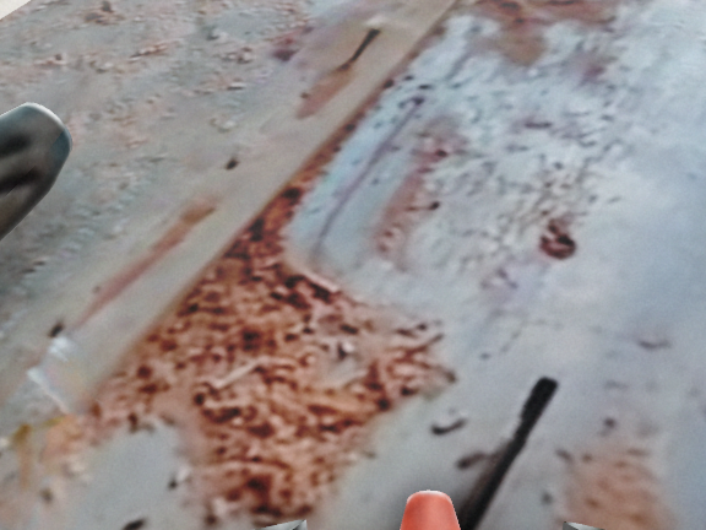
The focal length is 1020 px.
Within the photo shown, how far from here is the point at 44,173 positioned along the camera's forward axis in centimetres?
38.3

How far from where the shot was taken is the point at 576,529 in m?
0.204

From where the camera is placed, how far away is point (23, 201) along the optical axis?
1.239 ft

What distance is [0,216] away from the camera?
0.369 meters

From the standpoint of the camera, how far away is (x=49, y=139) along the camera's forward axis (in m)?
0.387

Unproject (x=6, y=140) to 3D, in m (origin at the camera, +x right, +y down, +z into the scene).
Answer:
(-0.129, -0.046, 0.375)

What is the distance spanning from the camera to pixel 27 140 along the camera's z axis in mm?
379

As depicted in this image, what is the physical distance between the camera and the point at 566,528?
0.715ft

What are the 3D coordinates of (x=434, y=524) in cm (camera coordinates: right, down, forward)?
(2.4, 7.7, 30.4)

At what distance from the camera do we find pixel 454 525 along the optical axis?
0.307 metres

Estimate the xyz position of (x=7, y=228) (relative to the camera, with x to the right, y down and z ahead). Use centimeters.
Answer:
(-12.9, -1.3, 37.6)

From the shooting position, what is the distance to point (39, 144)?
1.254 ft
